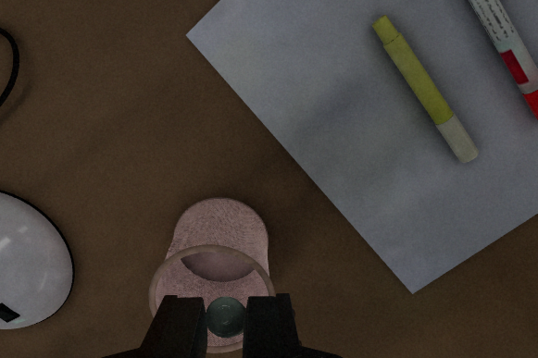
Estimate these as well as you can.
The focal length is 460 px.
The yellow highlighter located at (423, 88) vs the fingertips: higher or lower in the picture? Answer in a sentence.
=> The yellow highlighter located at (423, 88) is higher in the picture.
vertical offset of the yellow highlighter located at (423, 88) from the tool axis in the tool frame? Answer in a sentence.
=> Offset is 3.7 inches up.
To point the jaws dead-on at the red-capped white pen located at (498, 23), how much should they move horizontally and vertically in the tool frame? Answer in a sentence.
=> You'd go 7.0 inches right and 5.4 inches up.
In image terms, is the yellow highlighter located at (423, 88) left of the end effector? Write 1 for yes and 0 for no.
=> 0
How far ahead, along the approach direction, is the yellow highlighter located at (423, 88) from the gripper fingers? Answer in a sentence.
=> It's 7.5 inches.
